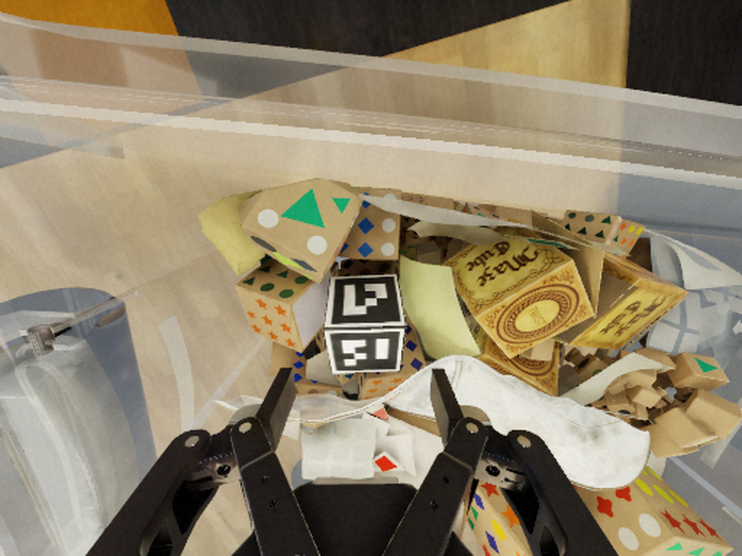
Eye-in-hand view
The separation between the fingertips and the tan patterned polyhedron @ (283, 225) measures 4.1 in.
The arm's lateral step to align the jaws with the point at (519, 371) is 4.5 in right.
The point at (560, 338) lies ahead of the gripper tips, along the gripper axis, by 0.8 in.
To center on the point at (299, 316), the arm must translate left.
Along the tool axis, the point at (519, 371) sits beyond the tool tip by 0.9 in.
In the photo, the point at (560, 338) is found to the right of the gripper.
Measured in the wrist cam image, the point at (560, 338)'s vertical distance from the end effector's aim line is 0.5 in up.
